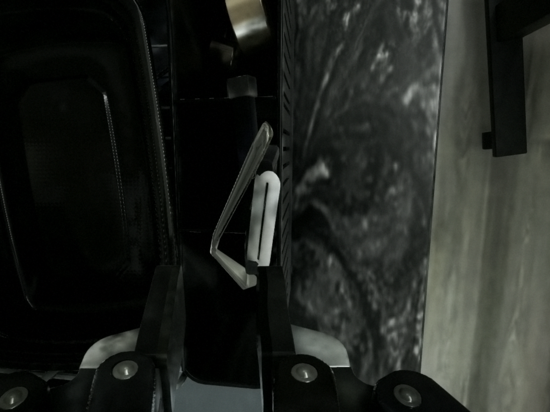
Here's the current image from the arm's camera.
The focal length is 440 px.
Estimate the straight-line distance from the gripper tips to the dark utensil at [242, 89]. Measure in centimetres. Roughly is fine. 10 cm
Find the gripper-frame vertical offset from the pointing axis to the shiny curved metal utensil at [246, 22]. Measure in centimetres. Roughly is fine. up: 6 cm
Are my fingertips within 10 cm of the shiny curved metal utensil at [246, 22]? no
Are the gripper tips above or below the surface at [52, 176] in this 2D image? below
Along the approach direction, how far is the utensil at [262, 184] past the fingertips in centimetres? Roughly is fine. 8 cm
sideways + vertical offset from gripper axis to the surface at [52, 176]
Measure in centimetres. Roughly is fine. left: 12 cm; down: 3 cm
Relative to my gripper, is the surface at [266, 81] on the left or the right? right
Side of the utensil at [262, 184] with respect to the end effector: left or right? right
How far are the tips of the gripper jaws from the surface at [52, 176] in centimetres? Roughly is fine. 21 cm
